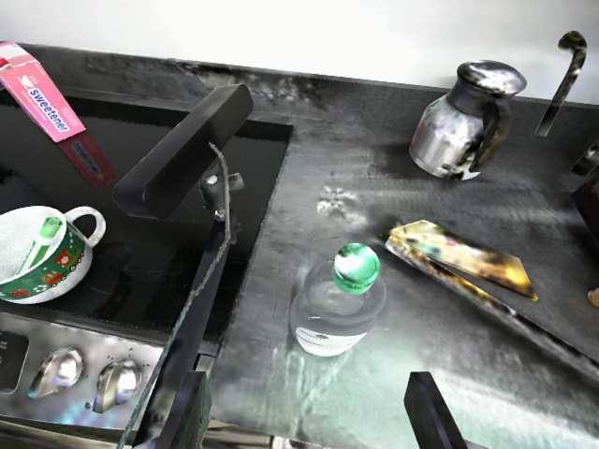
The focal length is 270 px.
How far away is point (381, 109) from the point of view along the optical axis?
63.8cm

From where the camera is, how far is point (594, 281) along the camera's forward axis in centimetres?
43.4

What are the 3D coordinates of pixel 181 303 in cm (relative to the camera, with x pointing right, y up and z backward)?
(-17.2, -11.5, -39.0)

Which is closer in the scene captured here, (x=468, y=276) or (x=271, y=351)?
(x=271, y=351)

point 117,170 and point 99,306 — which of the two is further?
point 117,170

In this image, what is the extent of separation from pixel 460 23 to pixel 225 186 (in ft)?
1.89

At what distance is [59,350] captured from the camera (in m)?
0.34

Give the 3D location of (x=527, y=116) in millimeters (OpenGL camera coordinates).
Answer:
(504, 239, -592)

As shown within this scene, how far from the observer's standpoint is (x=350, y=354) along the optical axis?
0.36m

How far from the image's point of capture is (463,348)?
369 mm

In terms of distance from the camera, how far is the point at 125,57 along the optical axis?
25.41 inches

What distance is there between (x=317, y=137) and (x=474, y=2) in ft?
1.20

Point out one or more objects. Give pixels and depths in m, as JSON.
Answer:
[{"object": "long thin strip", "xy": [435, 268], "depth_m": 0.415}, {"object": "packet", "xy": [422, 235], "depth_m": 0.458}, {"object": "pink sweetener box", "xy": [42, 107], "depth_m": 0.546}, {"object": "steel coffee carafe", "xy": [472, 119], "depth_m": 0.483}]

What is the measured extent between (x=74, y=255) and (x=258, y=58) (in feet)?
1.77

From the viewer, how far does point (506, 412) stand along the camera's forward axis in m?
0.33

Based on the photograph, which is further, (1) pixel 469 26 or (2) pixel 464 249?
(1) pixel 469 26

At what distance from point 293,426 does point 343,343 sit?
0.12m

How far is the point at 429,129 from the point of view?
1.739 feet
